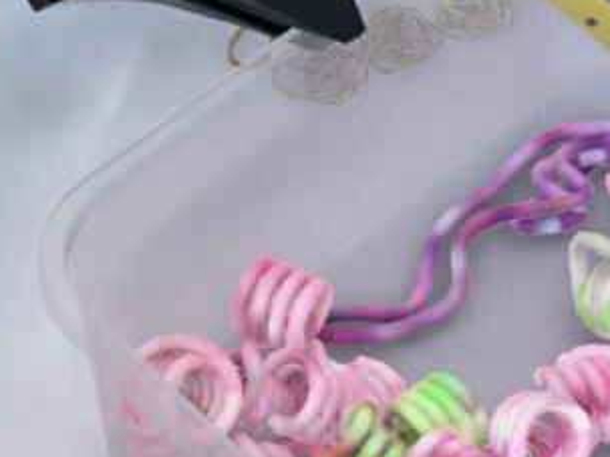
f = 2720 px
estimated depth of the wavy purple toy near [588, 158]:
1.181 meters
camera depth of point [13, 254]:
1.160 meters
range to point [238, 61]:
1.226 meters
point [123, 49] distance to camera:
1.226 meters
